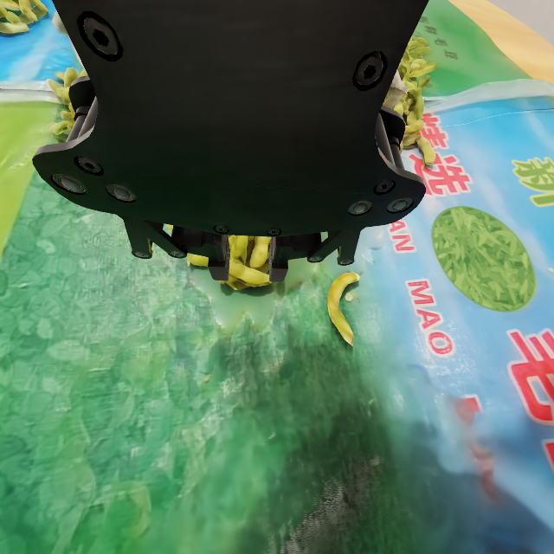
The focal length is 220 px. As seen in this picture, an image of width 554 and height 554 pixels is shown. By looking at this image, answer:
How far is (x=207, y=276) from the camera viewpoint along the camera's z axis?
7.12 inches

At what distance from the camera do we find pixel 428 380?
166mm

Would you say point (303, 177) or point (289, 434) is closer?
point (303, 177)

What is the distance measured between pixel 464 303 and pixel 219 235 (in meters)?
0.215

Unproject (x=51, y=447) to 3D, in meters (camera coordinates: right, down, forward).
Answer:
(-0.130, 0.099, 0.129)

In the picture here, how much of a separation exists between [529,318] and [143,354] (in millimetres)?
312

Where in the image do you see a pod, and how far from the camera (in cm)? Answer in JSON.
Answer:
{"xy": [333, 302], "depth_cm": 17.7}

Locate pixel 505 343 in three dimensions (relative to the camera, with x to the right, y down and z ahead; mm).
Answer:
(184, 53, 180)

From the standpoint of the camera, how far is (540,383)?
6.63 inches

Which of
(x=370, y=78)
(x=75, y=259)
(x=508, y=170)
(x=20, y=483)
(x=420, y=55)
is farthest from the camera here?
(x=420, y=55)

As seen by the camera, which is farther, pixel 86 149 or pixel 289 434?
pixel 289 434

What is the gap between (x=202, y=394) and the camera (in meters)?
0.151

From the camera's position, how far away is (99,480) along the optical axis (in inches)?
5.01

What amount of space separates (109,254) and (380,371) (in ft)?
0.745

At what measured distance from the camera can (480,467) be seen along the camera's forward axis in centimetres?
14.6

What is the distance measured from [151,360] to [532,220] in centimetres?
38.0

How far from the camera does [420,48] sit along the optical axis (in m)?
0.340

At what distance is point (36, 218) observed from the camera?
0.183 m
